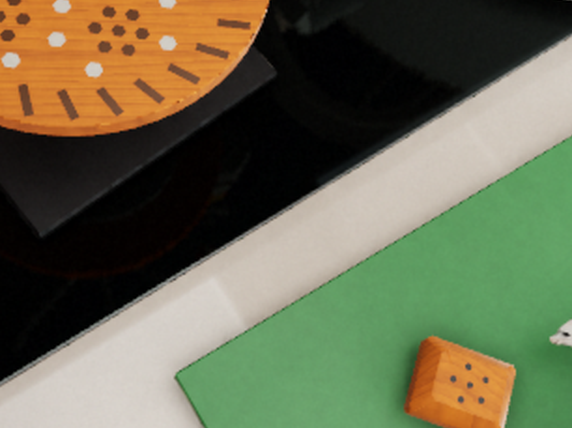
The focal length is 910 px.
Would a ruler show the orange-brown block at column 449, row 385 as wider than 6.7cm? Return a boolean.
Answer:
False
From where this photo was taken, how far away is the orange-brown block at column 449, row 385? (Unit: cm)
Answer:
About 40.5cm
